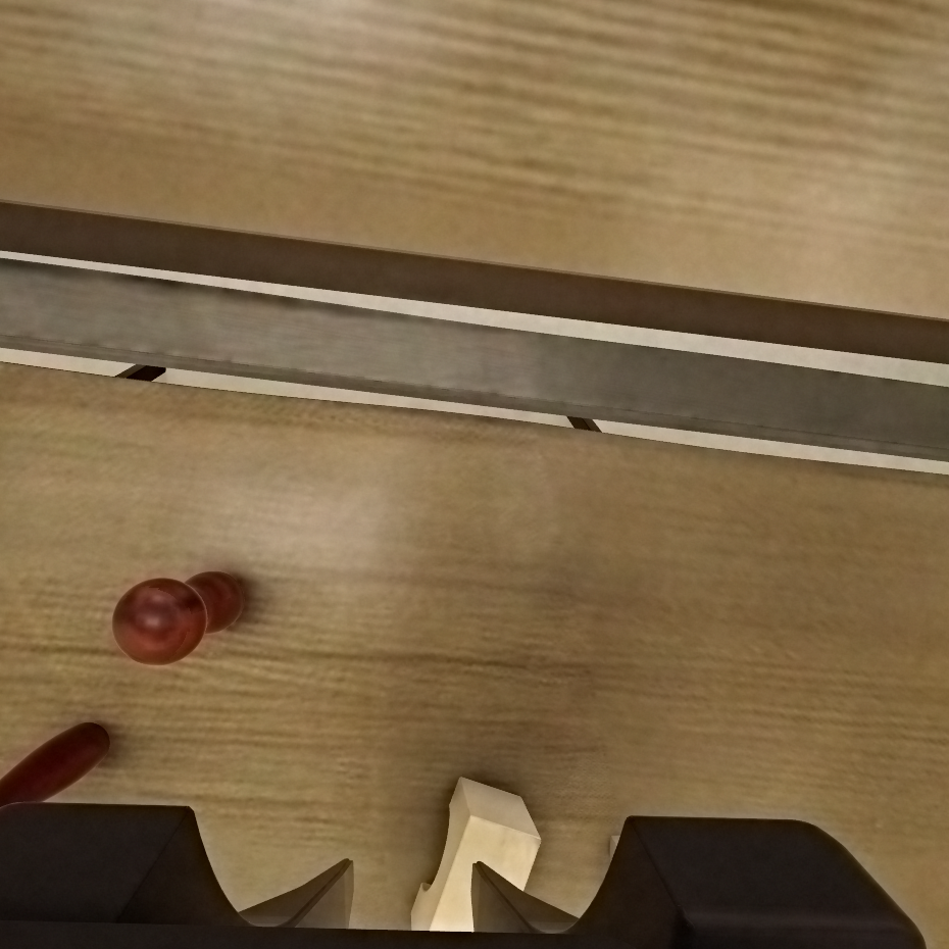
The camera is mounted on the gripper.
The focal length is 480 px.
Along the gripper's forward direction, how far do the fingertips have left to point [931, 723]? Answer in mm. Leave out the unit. 85
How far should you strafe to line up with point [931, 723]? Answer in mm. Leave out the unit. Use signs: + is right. 235
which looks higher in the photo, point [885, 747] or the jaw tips point [885, 747]
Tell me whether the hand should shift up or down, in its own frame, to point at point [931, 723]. down
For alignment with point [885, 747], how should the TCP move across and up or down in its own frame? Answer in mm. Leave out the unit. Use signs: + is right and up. 213, -24
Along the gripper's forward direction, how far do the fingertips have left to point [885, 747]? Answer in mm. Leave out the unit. 80
